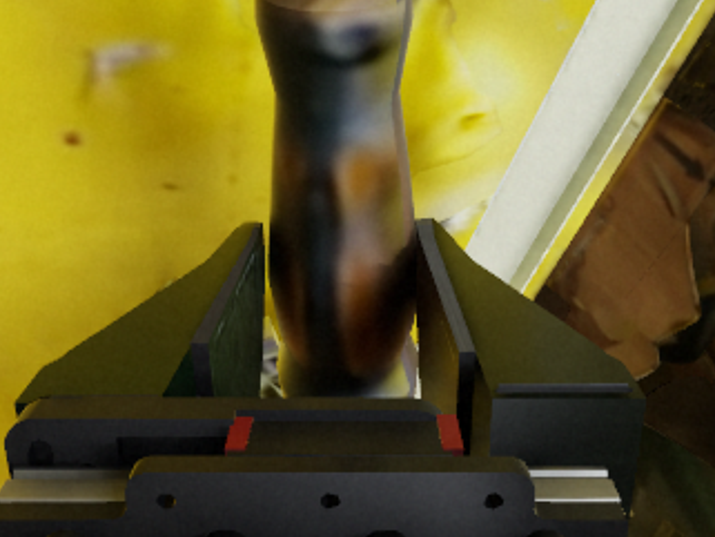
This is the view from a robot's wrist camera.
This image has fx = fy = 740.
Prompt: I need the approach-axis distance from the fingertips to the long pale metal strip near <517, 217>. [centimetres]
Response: It's 10.1 cm.

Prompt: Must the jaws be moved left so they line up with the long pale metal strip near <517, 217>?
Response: no

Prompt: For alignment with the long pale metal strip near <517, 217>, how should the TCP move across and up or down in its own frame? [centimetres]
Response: You'd move 6.6 cm to the right and 2.2 cm down.

